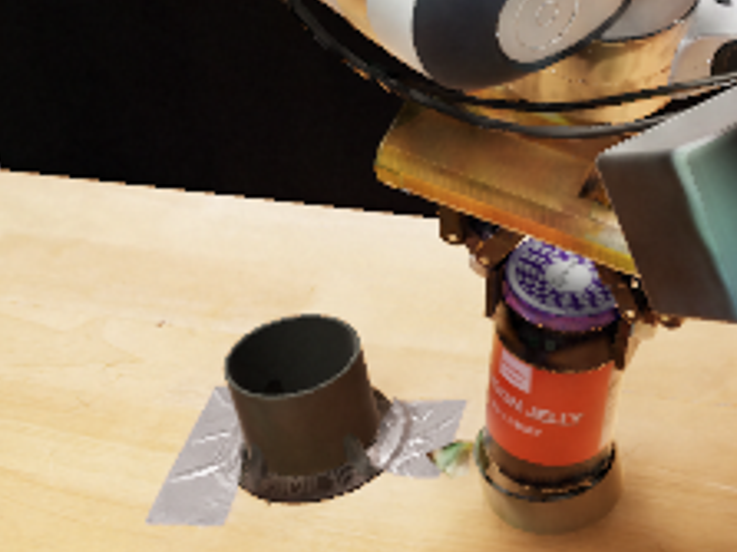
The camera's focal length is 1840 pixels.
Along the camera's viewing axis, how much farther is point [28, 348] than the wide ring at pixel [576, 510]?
About 0.255 m.
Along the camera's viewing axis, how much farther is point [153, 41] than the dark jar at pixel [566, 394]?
About 0.735 m.
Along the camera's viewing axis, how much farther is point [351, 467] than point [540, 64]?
About 0.349 m.
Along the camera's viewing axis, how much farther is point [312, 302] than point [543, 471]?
About 0.246 m.
